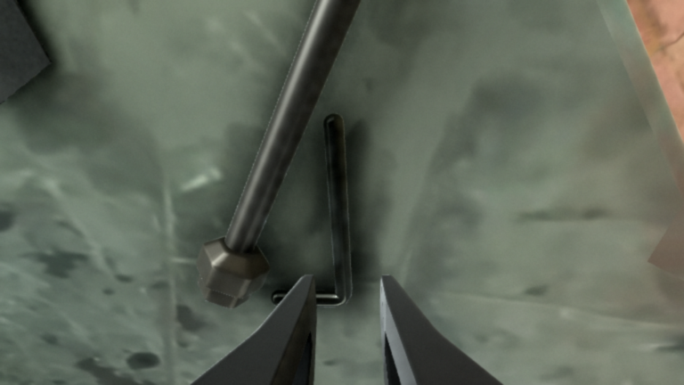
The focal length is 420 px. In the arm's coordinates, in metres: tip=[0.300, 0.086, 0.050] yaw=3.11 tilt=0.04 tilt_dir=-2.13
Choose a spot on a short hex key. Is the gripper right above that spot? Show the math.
Short hex key: at (337, 191)
Going straight down, the gripper lands at: (346, 257)
Offset right in the image ~ -0.003 m
Offset up in the image ~ 0.024 m
Image right, in the arm's axes = (cos(yaw), sin(yaw)) = (cos(3.11), sin(3.11)) = (-1.000, 0.032)
Image up, in the arm's axes = (-sin(yaw), cos(yaw)) = (-0.032, -1.000)
Move = offset right * image right + offset up * image up = -0.003 * (-1.000, 0.032) + 0.024 * (-0.032, -1.000) = (0.002, -0.024) m
New position = tip + move = (0.300, 0.086) + (0.002, -0.024) = (0.302, 0.062) m
Distance to move = sqrt(0.002**2 + (-0.024)**2) = 0.024 m
Lined up (within 0.02 m)? 0.024 >= 0.02, so no
